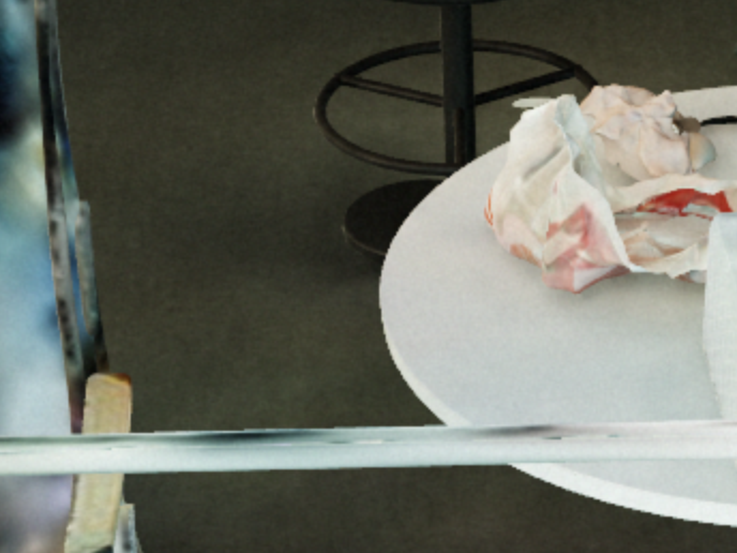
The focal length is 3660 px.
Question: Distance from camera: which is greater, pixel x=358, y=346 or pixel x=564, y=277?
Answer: Pixel x=358, y=346.

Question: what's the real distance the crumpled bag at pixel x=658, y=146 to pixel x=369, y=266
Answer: 1.50 meters.

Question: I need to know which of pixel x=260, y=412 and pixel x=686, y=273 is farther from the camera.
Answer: Pixel x=260, y=412.

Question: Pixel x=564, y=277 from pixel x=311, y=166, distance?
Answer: 2.02 meters.

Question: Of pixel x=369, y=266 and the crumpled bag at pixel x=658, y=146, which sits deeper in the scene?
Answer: Pixel x=369, y=266.

